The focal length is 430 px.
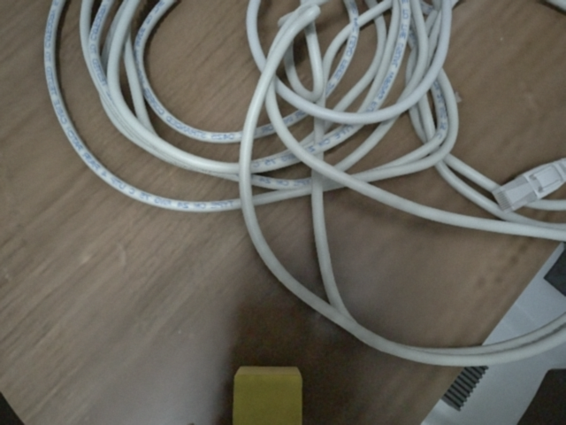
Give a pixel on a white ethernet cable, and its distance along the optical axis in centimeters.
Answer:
[416,73], 19.7 centimeters

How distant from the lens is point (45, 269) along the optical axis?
188 millimetres

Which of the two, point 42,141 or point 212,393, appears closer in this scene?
point 212,393

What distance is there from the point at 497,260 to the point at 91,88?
8.20 inches

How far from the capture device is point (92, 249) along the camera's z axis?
19.0 centimetres

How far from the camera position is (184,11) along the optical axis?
8.59 inches

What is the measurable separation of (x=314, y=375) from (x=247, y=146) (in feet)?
0.33

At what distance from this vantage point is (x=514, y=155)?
0.20 meters

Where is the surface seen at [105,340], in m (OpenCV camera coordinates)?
(-0.076, 0.055, 0.182)

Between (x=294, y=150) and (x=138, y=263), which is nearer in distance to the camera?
(x=294, y=150)

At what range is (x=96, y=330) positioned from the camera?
7.18 inches

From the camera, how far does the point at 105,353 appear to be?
180mm

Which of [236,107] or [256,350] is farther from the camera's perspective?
[236,107]

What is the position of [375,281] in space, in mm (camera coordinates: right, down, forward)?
(41, 31, 190)

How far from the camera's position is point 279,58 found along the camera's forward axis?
172 millimetres

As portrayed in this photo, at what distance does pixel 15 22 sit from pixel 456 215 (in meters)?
0.23

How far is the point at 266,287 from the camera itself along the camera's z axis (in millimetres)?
188

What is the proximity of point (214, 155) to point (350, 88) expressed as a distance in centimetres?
7.5
